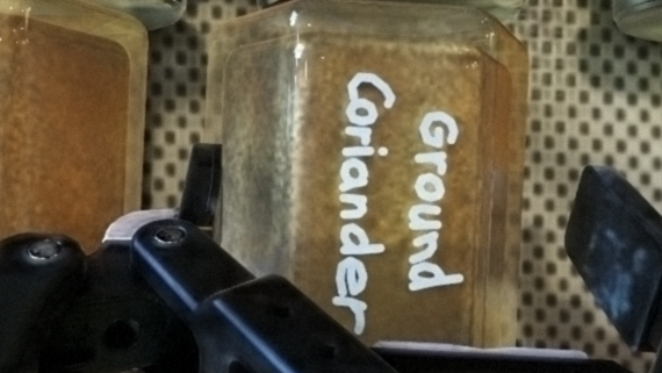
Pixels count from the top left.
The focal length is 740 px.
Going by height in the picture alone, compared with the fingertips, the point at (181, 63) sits higher.
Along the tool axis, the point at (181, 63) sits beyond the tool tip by 4.8 centimetres.
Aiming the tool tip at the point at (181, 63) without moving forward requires 5.4 centimetres left and 1.2 centimetres up.
